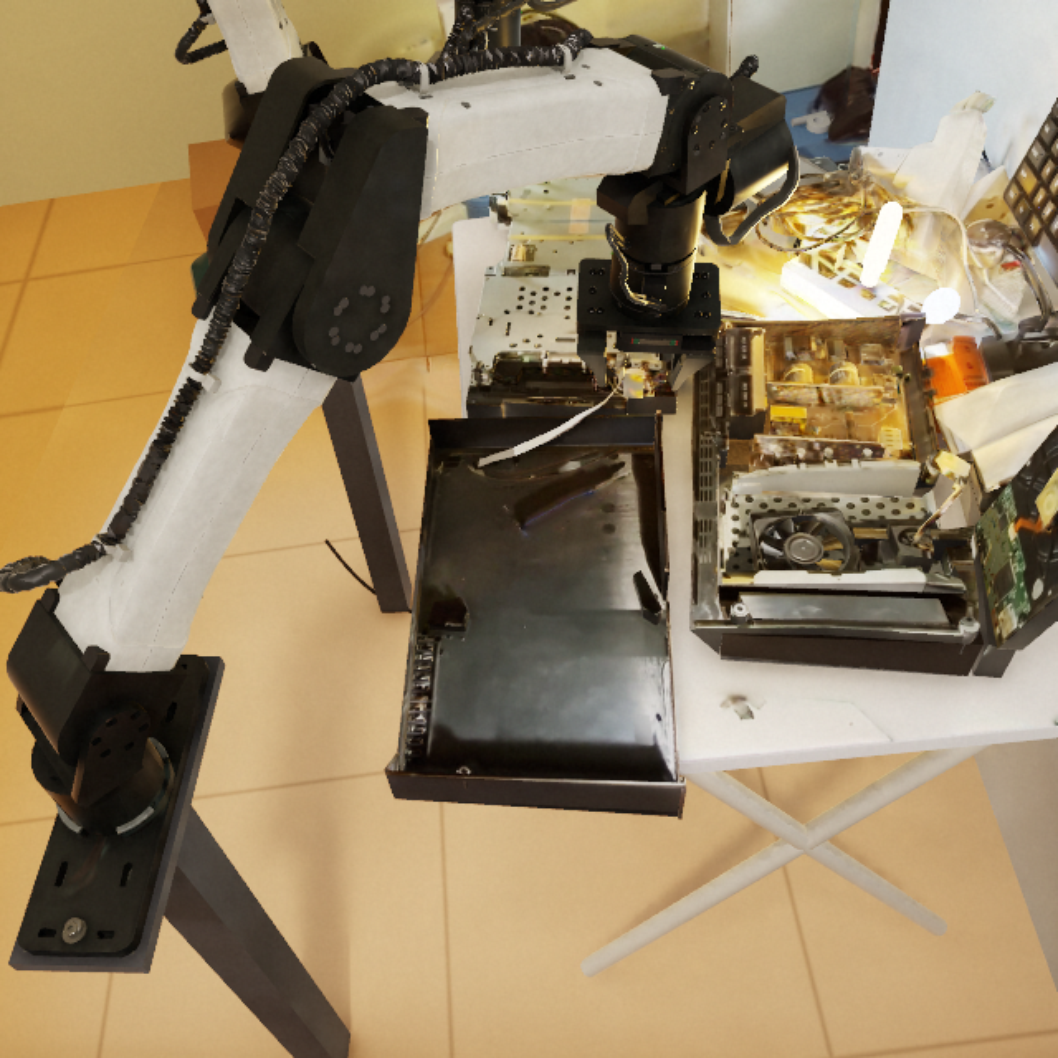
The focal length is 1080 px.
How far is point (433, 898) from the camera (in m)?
1.312
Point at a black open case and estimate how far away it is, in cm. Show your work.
Location: (518, 668)
Opposite edges: (413, 596), (669, 614)
Apparent span = √((669 - 413)² + (614 - 596)²) = 257 px
Actual span ≈ 18.4 cm
Distance = focal length · actual span / apparent span = 1080 · 18.4 / 257 = 77.3 cm
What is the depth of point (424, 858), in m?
1.345
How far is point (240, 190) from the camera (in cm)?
52.9
